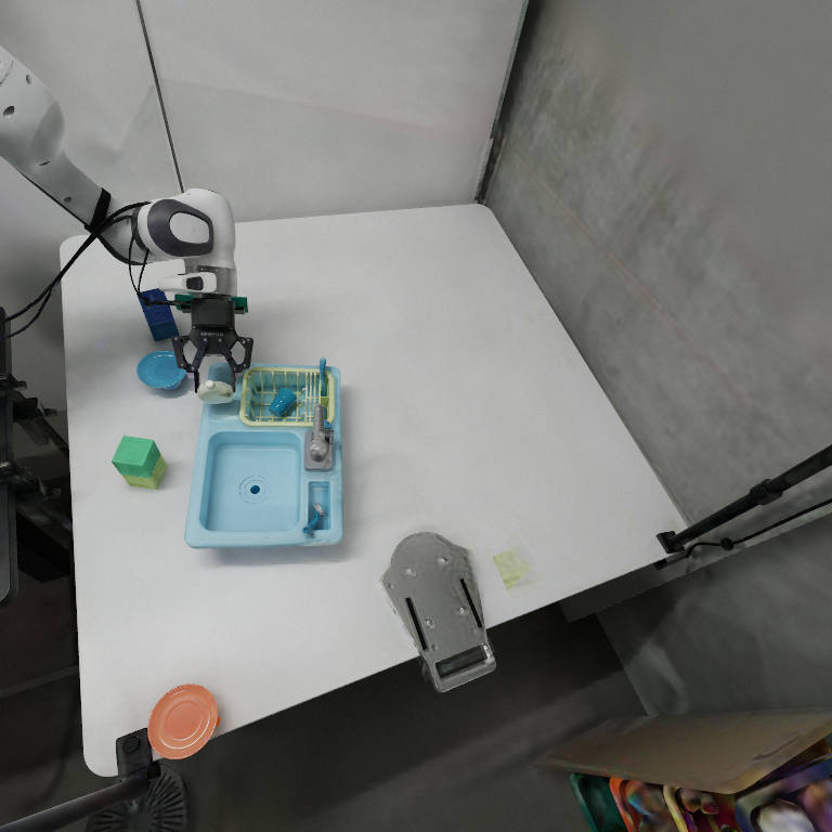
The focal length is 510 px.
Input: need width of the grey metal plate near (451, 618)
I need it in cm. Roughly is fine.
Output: Roughly 16 centimeters
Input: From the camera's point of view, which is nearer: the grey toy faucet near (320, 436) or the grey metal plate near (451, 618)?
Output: The grey toy faucet
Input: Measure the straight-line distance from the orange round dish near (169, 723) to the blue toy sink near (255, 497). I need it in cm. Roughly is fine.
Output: Roughly 38 centimeters
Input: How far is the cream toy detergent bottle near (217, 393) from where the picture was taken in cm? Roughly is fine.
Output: Roughly 92 centimeters
